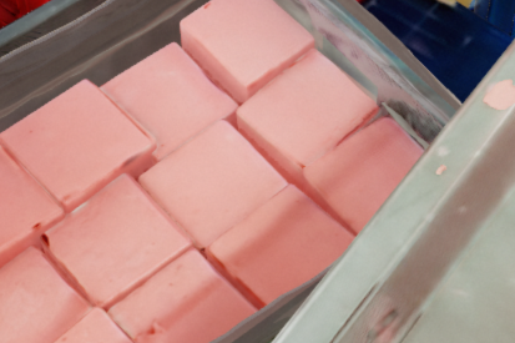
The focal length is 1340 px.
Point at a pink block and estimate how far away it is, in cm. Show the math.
Position in the image: (82, 126)
Opposite edges: (41, 184), (122, 108)
Span in the image = √((122 - 41)² + (184 - 108)²) = 111 px
Physical span ≈ 9.3 cm
Distance from the camera = focal length · physical span / span in the image = 1340 · 9.3 / 111 = 112.3 cm
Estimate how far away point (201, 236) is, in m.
1.035
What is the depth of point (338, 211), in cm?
103.1
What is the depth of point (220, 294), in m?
0.995
